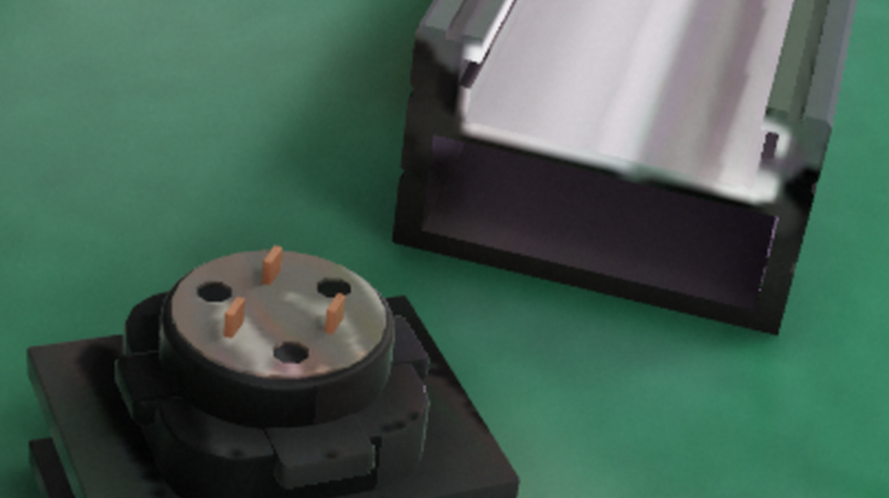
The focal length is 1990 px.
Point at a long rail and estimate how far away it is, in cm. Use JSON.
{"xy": [594, 1], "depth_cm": 34.8}
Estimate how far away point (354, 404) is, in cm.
24.1
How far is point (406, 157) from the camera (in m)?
0.313
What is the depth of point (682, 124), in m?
0.319
